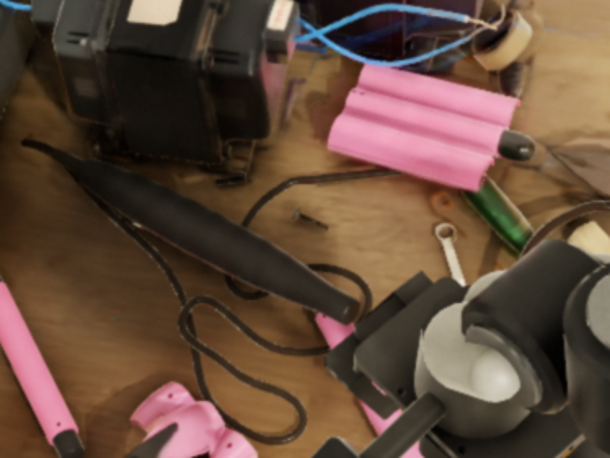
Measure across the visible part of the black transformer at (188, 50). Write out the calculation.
True span ≈ 16.3 cm
Opposite edges: (39, 35), (290, 61)
Span in the image = √((290 − 39)² + (61 − 35)²) = 252 px
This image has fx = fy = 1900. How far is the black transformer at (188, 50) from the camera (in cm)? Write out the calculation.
Depth = focal length × true span / span in the image = 1900 × 16.3 / 252 = 122.9 cm
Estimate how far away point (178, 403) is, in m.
1.149
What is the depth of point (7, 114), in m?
1.283
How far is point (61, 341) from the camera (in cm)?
119.5
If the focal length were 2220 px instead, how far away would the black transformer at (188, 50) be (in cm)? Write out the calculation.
Depth = focal length × true span / span in the image = 2220 × 16.3 / 252 = 143.6 cm
